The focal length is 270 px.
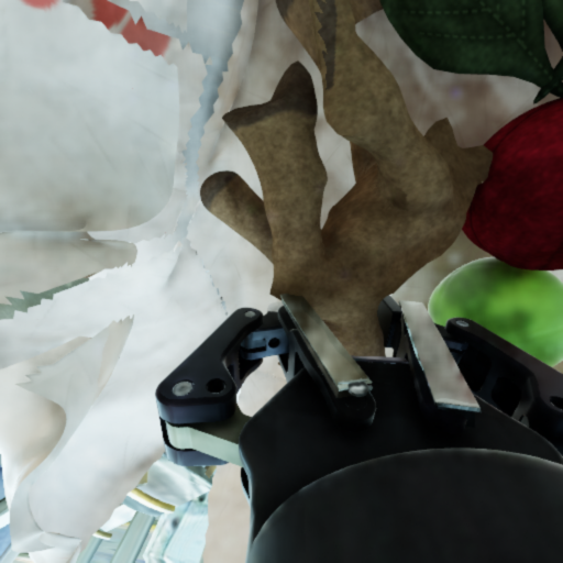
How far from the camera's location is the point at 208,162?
0.616 ft

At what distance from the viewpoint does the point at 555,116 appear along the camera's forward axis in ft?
0.366

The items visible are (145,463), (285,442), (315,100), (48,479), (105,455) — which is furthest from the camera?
(145,463)

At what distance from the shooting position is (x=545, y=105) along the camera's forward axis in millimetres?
122

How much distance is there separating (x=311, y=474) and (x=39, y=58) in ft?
0.478

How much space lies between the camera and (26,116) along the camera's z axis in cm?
8.8

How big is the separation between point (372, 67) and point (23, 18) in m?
0.110

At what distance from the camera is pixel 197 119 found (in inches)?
7.23

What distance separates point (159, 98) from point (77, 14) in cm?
3.0

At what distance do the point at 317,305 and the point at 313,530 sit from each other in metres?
0.095

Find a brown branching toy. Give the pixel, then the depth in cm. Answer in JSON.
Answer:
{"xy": [437, 177], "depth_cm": 10.2}

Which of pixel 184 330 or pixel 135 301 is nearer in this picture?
pixel 135 301

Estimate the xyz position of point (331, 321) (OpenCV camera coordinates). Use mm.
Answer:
(25, 20, 136)

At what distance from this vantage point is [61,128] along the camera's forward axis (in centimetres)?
9.5

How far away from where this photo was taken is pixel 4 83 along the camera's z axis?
0.275 ft

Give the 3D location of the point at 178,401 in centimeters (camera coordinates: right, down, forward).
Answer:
(-2.9, 3.3, 7.4)

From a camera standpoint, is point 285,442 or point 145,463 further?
point 145,463

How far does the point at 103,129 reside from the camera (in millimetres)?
104
